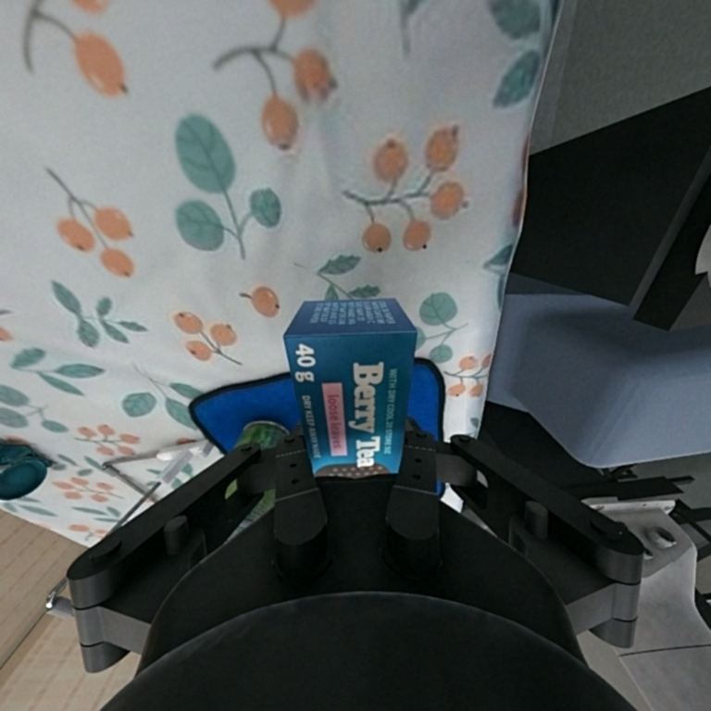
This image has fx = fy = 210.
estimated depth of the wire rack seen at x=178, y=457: 10 inches
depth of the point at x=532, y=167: 10 inches
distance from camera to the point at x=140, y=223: 6 inches
